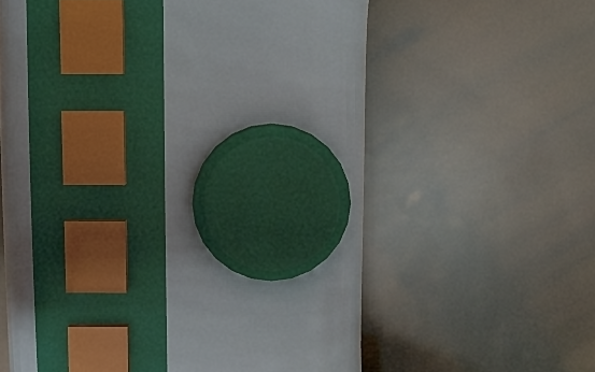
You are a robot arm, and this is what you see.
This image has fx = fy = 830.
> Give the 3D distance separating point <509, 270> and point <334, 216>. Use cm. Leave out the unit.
6.7
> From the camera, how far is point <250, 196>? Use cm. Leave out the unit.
13.4
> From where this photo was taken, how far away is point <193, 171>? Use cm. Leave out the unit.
13.6
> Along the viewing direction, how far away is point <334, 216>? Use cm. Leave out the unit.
13.5
